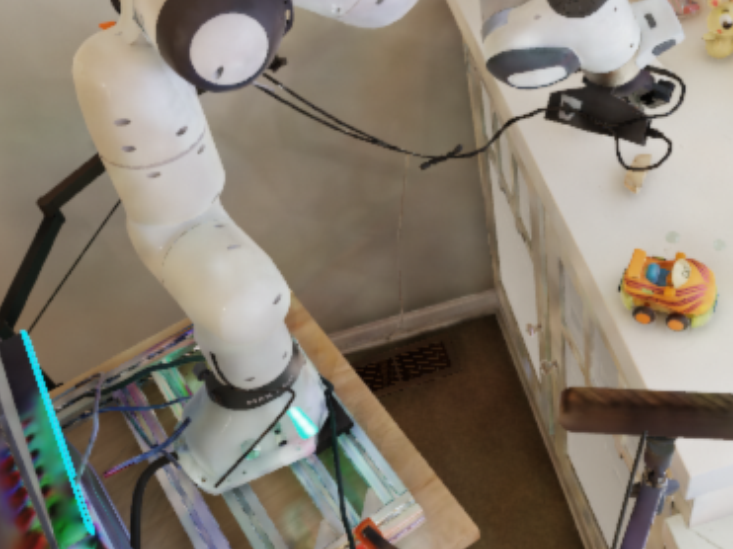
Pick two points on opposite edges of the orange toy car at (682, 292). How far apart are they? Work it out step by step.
Real size ≈ 12.3 cm
Edge pixels: (620, 278), (716, 300)
Size in the image = √((716 − 620)² + (300 − 278)²) = 98 px
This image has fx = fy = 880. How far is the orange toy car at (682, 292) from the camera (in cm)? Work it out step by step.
Depth = focal length × real size / size in the image = 880 × 12.3 / 98 = 110.4 cm
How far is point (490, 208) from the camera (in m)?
2.126
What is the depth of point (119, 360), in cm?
144.9
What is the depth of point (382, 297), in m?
2.413
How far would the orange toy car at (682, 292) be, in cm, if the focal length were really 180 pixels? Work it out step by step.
Depth = focal length × real size / size in the image = 180 × 12.3 / 98 = 22.6 cm
